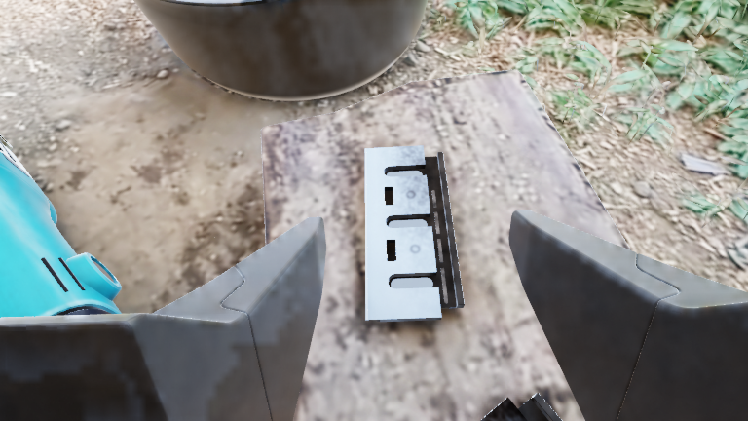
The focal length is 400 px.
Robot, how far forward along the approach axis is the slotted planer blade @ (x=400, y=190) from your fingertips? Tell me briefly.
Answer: 64 mm or so.
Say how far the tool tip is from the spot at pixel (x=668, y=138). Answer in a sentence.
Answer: The fingertips are 247 mm from the spot at pixel (x=668, y=138).
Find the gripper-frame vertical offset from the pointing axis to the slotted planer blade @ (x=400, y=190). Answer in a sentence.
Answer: The TCP, moving up or down in the end effector's frame to center on the slotted planer blade @ (x=400, y=190), needs to go 15 mm down.
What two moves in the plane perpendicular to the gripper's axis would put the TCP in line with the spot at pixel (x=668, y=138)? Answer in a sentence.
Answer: The alignment correction needed for the spot at pixel (x=668, y=138) in the end effector's frame is 184 mm to the right and 21 mm down.
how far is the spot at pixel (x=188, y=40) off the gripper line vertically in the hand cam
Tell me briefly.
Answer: About 39 mm up.
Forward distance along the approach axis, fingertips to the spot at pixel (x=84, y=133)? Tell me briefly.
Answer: 183 mm along the approach axis.
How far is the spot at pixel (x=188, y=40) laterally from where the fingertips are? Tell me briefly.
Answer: Roughly 129 mm to the left.
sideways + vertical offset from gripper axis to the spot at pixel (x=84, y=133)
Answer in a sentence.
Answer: The alignment correction needed for the spot at pixel (x=84, y=133) in the end effector's frame is 218 mm to the left and 22 mm down.
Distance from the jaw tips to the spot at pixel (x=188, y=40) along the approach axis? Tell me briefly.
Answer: Close to 178 mm.
